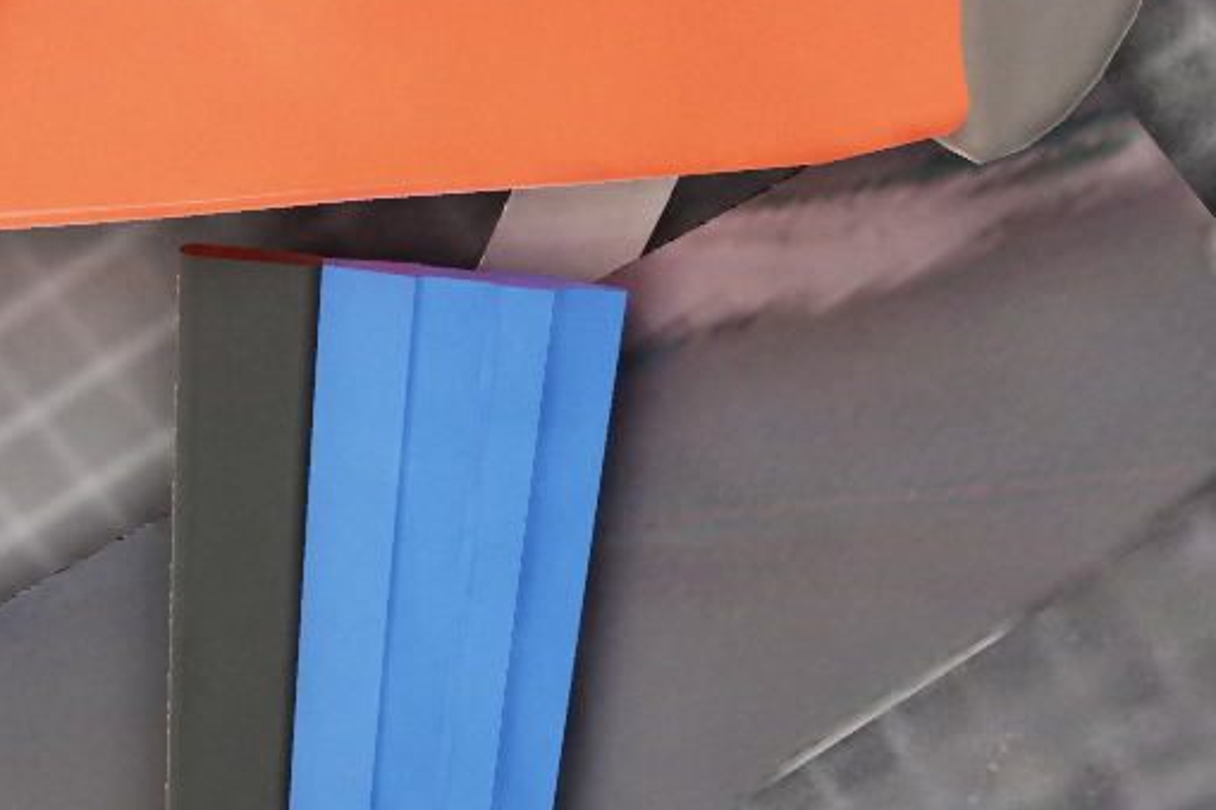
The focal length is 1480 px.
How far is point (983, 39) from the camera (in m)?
0.117
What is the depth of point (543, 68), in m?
0.121
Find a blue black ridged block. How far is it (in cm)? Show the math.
Position in the image: (299, 624)
Opposite edges: (170, 650), (570, 686)
Apparent size = sqrt((570 - 170)^2 + (686 - 650)^2) = 402 px
Real size: about 4.2 cm
Depth = focal length * real size / apparent size = 1480 * 4.2 / 402 = 15.5 cm
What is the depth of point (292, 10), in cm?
12.1
